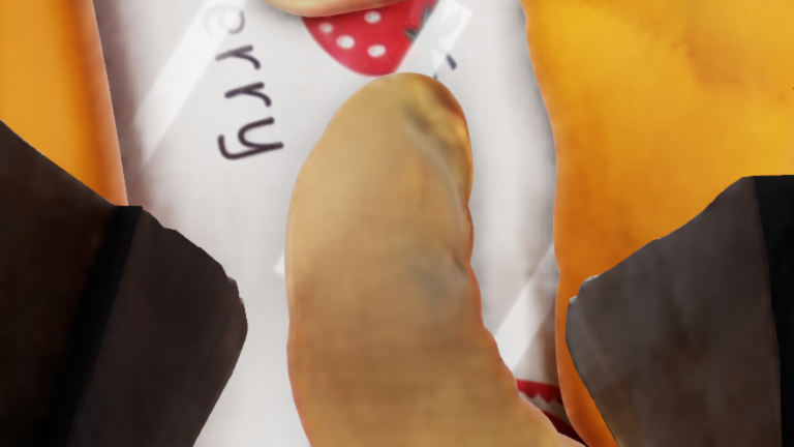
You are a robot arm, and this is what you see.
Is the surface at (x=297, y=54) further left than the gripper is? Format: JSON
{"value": true}
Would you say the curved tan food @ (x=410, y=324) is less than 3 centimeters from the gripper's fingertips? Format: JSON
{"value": true}
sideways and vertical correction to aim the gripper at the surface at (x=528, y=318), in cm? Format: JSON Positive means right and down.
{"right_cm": 3.2, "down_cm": 3.6}
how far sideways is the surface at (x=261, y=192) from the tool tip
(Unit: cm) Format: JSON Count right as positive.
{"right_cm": -3.7}
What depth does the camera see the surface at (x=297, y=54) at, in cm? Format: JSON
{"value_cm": 14.9}
